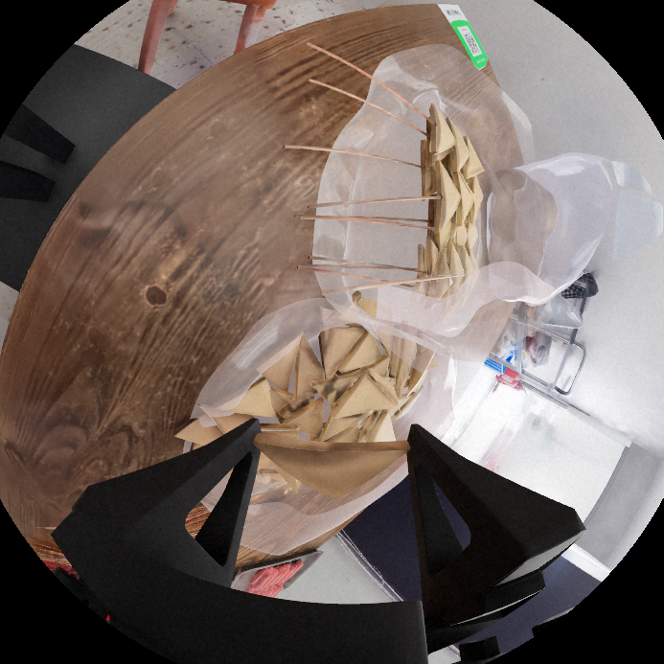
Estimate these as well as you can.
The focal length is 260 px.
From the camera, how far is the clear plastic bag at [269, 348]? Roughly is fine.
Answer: Estimated at 18 centimeters.
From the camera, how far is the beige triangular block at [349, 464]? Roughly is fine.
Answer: Estimated at 9 centimeters.
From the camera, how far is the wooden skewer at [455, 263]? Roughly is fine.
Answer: Estimated at 23 centimeters.
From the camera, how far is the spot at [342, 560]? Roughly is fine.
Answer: Estimated at 84 centimeters.
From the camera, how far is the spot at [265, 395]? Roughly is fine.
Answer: Estimated at 20 centimeters.
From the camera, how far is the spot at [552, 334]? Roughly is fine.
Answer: Estimated at 114 centimeters.
